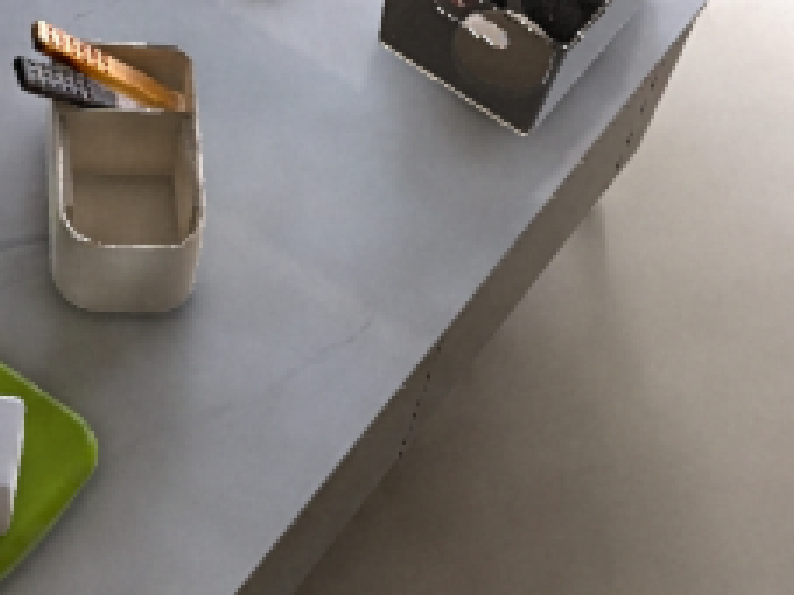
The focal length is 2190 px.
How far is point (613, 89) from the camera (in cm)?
216.7
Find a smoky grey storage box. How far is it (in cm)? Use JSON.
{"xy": [505, 85], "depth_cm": 206.1}
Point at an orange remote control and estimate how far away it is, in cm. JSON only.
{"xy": [152, 92], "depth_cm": 193.2}
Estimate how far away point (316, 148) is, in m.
2.046
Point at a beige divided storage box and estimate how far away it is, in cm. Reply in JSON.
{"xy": [134, 183], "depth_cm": 197.2}
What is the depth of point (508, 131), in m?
2.110
